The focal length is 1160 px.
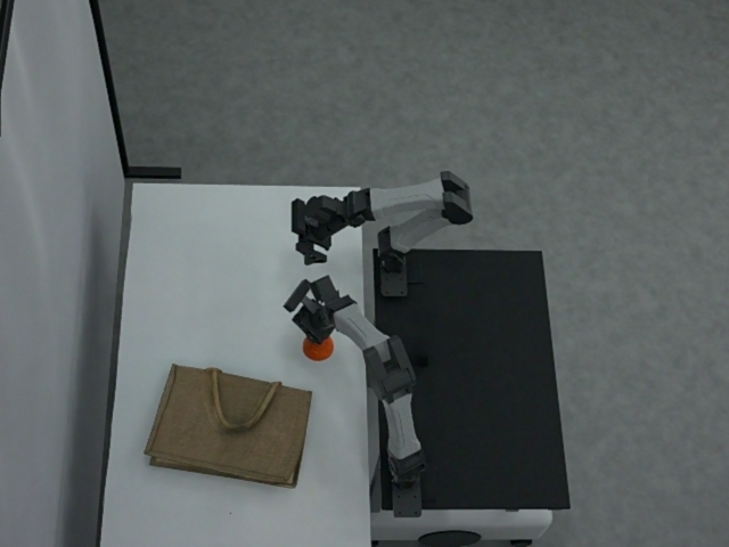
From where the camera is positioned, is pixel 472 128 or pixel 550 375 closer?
pixel 550 375

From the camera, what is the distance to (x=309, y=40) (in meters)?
4.591

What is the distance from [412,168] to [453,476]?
5.481 feet

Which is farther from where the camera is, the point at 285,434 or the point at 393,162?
the point at 393,162

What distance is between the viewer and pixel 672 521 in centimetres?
379.3

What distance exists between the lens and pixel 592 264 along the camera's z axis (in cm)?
421.8

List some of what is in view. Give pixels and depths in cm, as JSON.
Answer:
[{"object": "brown bag", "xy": [232, 442], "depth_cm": 297.7}]

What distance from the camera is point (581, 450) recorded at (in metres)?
3.882

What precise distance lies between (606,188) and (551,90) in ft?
1.568

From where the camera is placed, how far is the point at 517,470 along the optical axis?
9.758 ft

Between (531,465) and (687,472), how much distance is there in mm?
1117

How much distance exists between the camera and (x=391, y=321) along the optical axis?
10.305ft

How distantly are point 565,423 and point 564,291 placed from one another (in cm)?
50.3

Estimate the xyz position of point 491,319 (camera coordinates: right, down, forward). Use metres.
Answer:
(0.347, 0.126, 3.168)

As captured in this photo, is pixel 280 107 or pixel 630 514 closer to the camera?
pixel 630 514

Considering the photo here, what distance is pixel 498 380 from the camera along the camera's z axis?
10.126 ft

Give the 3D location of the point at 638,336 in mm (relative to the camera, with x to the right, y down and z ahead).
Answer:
(967, 223, 4097)

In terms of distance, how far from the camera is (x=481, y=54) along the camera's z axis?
15.181 ft
